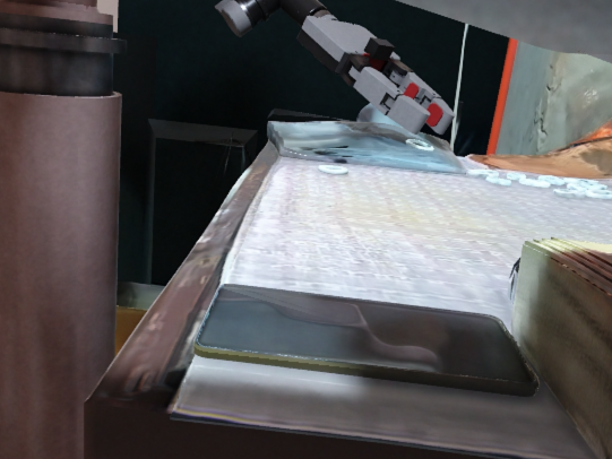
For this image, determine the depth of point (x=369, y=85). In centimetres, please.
91.6 cm
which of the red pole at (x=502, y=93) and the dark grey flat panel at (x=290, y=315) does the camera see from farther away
The red pole
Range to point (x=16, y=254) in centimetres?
62.5 cm
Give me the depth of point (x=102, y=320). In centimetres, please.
70.1 cm
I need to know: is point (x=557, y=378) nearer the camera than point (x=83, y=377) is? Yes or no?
Yes
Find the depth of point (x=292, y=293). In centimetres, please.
35.9 cm
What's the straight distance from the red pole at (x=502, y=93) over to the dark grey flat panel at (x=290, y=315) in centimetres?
113.5 cm
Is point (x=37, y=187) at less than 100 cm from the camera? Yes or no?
Yes
